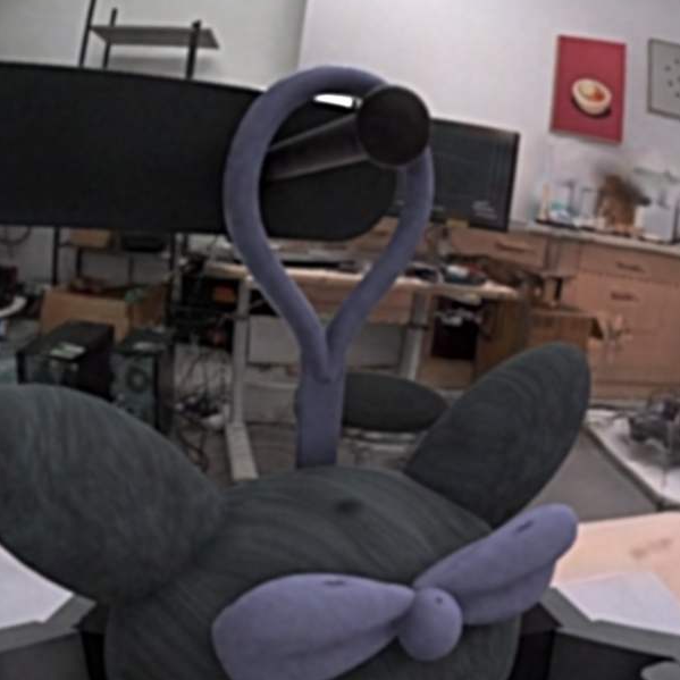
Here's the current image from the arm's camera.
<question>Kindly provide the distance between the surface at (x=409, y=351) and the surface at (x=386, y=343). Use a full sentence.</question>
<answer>The actual distance between the surface at (x=409, y=351) and the surface at (x=386, y=343) is close to 84 mm.</answer>
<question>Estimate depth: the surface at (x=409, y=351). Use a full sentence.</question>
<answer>The distance between the camera and the surface at (x=409, y=351) comes out to 1768 mm.</answer>
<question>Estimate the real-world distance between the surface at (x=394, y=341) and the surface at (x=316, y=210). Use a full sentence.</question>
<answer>Going straight from the surface at (x=394, y=341) to the surface at (x=316, y=210) covers 1720 mm.</answer>
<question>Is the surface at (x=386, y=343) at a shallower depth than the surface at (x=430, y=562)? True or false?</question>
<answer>False</answer>
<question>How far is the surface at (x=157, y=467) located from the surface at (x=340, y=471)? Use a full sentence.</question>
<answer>A string stretched from the surface at (x=157, y=467) to the surface at (x=340, y=471) would measure 26 mm.</answer>
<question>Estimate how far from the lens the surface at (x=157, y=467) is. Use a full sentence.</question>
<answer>In this image, the depth of the surface at (x=157, y=467) is roughly 50 mm.</answer>
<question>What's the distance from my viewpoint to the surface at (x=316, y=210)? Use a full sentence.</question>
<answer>Along the camera's viewing axis, the surface at (x=316, y=210) is 88 mm out.</answer>
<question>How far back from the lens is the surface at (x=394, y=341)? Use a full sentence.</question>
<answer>The estimated depth of the surface at (x=394, y=341) from the camera is 1797 mm.</answer>
